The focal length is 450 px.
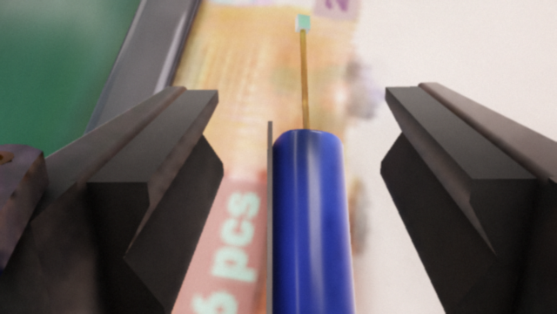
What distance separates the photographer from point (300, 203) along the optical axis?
108 mm

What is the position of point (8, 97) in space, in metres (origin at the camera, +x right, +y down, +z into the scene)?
(-0.091, -0.020, 0.151)

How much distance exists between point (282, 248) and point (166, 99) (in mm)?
43

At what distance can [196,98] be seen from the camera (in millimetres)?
96

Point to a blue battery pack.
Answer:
(311, 238)

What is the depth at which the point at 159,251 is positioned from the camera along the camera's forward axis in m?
0.066

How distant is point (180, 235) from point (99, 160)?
21 millimetres

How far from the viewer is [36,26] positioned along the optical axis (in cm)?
16.4

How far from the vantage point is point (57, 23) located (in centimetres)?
16.5

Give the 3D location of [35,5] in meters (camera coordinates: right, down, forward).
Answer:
(-0.092, -0.057, 0.169)

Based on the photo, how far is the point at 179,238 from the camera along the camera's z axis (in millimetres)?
73

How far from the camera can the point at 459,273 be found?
61 millimetres

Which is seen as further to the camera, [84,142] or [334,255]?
[334,255]

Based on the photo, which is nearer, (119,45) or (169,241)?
(169,241)

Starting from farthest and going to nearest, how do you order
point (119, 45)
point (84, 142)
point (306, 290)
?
point (119, 45) > point (306, 290) > point (84, 142)

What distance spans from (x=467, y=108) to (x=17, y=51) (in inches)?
6.01

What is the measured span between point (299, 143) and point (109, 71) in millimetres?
80

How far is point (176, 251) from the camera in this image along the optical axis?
7.0 cm
